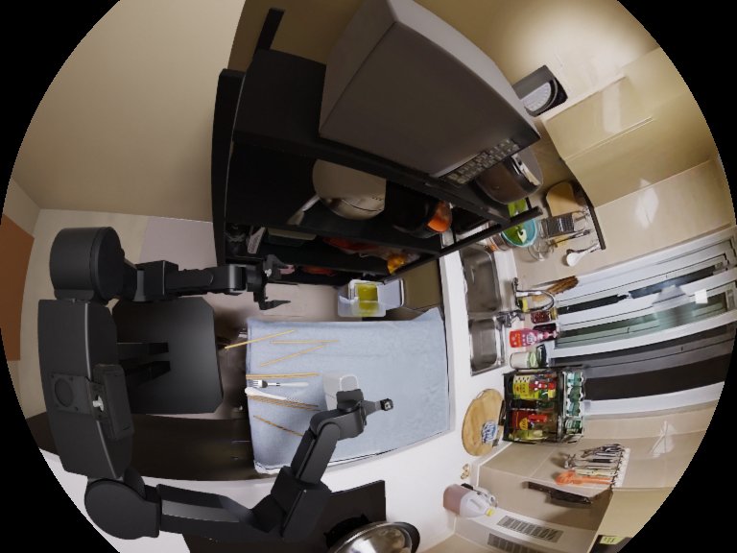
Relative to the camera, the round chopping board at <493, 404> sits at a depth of one hundred nine centimetres.
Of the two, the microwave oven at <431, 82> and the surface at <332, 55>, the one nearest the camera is the microwave oven at <431, 82>.
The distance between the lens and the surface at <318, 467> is forty-two centimetres.
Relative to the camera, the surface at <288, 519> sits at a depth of thirty-three centimetres.
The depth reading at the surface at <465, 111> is thirty-eight centimetres.
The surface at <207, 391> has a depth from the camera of one hundred three centimetres.
